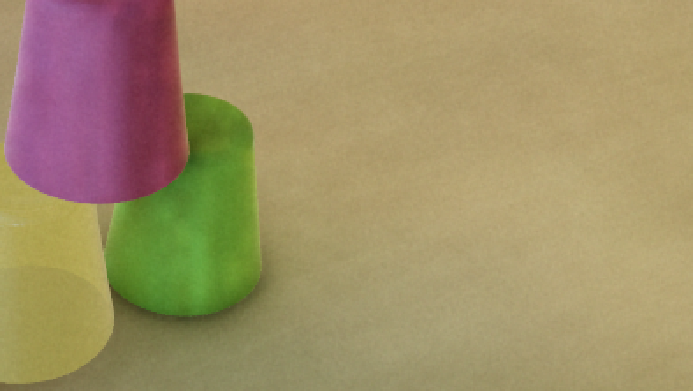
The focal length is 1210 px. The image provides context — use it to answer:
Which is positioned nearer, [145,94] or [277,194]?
[145,94]

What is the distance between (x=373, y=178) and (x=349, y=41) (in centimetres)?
14.6

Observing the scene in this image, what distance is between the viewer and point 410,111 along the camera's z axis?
2.409 feet

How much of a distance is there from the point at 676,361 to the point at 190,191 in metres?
0.251

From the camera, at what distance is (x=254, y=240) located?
578 millimetres

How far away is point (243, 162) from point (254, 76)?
0.205m

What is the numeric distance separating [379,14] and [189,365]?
351 mm

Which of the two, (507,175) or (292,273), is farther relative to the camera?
(507,175)

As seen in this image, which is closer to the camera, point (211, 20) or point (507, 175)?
point (507, 175)

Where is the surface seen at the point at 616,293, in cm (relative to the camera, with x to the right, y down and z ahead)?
(14.0, 5.1, 62.6)

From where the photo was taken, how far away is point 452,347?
0.579 meters

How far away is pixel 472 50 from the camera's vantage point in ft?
2.634

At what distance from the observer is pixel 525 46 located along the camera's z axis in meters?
0.817

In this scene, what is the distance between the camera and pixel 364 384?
21.77 inches

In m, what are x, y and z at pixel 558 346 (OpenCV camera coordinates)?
(0.103, 0.073, 0.590)

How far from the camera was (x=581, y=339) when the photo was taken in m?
0.596

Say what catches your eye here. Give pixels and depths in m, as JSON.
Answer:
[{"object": "yellow plastic cup", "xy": [9, 307], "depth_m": 0.506}, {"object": "purple plastic cup", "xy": [113, 136], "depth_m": 0.482}]

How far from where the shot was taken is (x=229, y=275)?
22.42 inches
